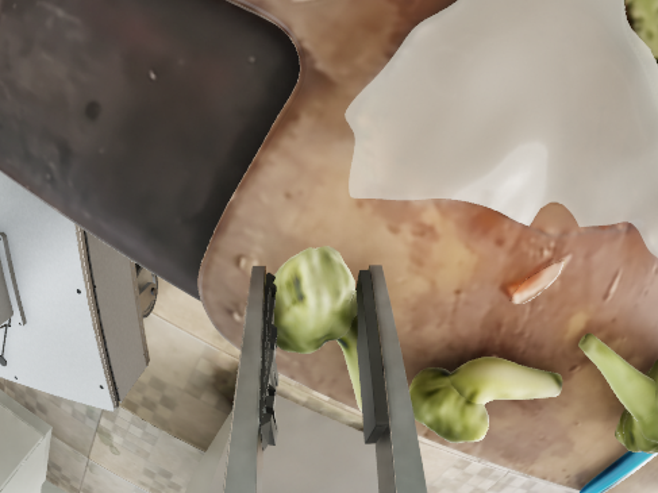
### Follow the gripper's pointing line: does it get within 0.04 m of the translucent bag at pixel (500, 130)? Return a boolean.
false

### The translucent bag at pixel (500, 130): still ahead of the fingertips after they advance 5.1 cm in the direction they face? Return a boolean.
false

